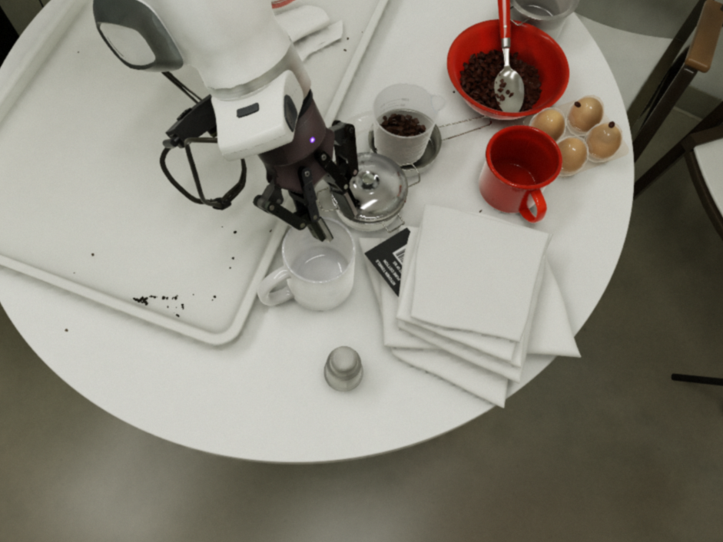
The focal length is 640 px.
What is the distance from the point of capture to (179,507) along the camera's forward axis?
1.356 metres

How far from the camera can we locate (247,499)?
1368 millimetres

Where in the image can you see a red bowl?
(556, 71)

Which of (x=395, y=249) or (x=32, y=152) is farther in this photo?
(x=32, y=152)

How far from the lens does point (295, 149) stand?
0.595 metres

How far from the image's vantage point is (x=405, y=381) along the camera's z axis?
751 mm

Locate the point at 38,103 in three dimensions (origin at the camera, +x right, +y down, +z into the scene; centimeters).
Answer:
(-45.4, -23.6, 86.8)

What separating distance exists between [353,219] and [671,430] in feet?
3.443

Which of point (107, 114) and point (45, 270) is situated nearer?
point (45, 270)

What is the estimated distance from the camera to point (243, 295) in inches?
30.27

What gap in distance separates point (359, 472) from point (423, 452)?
147 millimetres

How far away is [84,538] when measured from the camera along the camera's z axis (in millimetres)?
1326

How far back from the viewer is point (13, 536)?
1322 mm

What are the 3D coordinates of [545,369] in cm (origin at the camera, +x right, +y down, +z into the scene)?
(42.1, 22.4, 149.7)

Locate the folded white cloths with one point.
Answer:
(505,259)

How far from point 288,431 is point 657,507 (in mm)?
1022

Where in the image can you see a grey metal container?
(536, 0)

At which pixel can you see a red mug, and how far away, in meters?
(514,160), 0.859 meters

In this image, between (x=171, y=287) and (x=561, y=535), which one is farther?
(x=561, y=535)

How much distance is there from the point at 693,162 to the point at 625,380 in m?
0.526

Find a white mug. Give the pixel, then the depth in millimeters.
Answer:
(305, 262), 792 millimeters

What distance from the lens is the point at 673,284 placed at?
158.8cm
